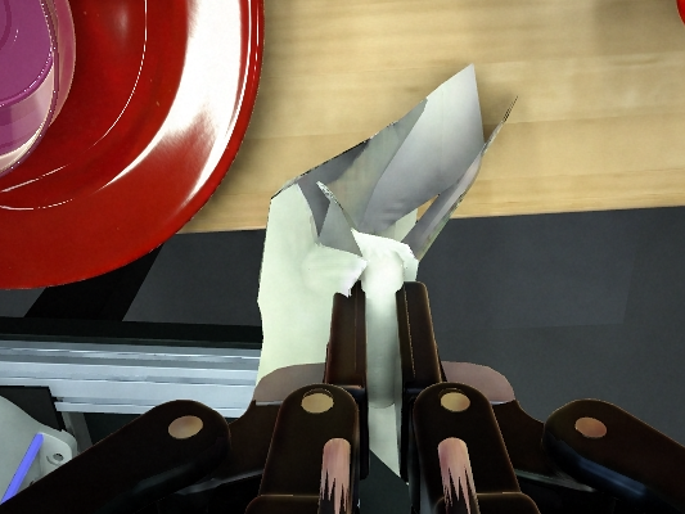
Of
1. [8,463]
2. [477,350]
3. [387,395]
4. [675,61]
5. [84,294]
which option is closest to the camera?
[387,395]

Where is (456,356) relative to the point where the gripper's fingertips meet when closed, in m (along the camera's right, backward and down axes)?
(0.277, -1.470, 0.235)

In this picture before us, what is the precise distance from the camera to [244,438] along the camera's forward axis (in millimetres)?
98

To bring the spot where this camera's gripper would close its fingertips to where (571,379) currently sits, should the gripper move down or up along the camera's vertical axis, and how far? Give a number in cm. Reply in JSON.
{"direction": "down", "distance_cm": 29.9}

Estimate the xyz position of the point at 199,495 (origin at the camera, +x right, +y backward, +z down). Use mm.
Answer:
(-20, -90, 33)

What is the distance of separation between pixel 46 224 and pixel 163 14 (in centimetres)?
10.8

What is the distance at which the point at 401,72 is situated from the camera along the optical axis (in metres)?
0.267

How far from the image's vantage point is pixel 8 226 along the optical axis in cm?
29.5

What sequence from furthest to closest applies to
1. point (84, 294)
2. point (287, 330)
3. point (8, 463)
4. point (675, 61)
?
point (84, 294)
point (8, 463)
point (675, 61)
point (287, 330)

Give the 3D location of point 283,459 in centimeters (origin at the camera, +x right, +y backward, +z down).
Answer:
(-0.8, -8.6, 2.7)

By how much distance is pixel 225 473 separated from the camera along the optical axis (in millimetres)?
91

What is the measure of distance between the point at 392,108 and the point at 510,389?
7.39 inches

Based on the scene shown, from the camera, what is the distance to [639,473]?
8.2cm

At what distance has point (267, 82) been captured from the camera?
10.72 inches

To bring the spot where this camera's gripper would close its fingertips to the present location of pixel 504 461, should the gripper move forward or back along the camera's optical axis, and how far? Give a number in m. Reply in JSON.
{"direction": "back", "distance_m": 0.057}

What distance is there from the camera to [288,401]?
0.097 metres

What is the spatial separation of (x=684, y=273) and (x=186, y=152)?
4.787 feet

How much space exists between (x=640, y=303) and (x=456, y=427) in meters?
1.574

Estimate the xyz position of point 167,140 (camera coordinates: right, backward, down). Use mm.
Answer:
(-71, -269, -48)

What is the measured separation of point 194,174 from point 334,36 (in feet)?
0.262

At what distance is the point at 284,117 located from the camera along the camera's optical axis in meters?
0.280

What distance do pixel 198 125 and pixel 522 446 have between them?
204 mm

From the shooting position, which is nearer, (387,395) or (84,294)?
(387,395)

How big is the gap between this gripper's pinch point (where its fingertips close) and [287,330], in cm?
2.7

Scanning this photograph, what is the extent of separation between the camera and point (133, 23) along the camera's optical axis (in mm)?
259

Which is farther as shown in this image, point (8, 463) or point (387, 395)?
point (8, 463)
